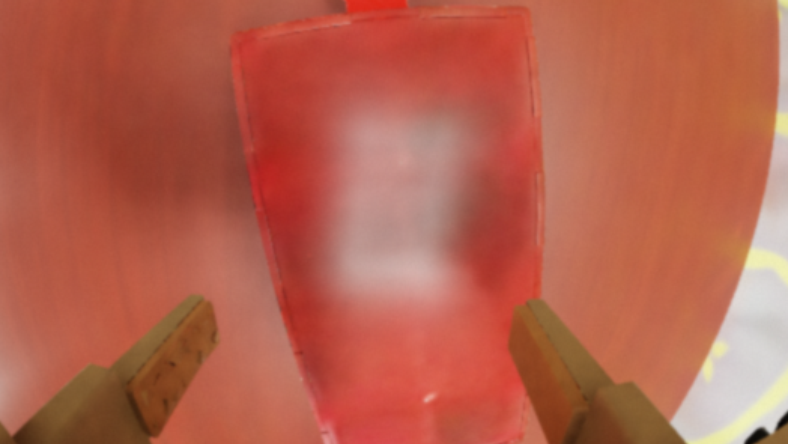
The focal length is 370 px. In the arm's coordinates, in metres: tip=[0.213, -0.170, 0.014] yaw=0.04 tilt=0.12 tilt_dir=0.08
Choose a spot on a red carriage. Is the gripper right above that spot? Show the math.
Red carriage: at (402, 175)
Going straight down, the gripper lands at: (357, 299)
Offset right in the image ≈ 0.012 m
Offset up in the image ≈ 0.032 m
Image right, in the arm's axes = (cos(yaw), sin(yaw)) = (cos(0.04), sin(0.04)) = (0.999, 0.040)
Image up, in the arm's axes = (-sin(yaw), cos(yaw)) = (-0.040, 0.999)
Move = offset right × image right + offset up × image up = 0.012 × (0.999, 0.040) + 0.032 × (-0.040, 0.999) = (0.011, 0.032) m
Target = tip + move = (0.213, -0.170) + (0.011, 0.032) = (0.224, -0.138) m
Distance to move = √(0.011² + 0.032²) = 0.034 m
Lined up (within 0.02 m)? 0.034 ≥ 0.02, so no
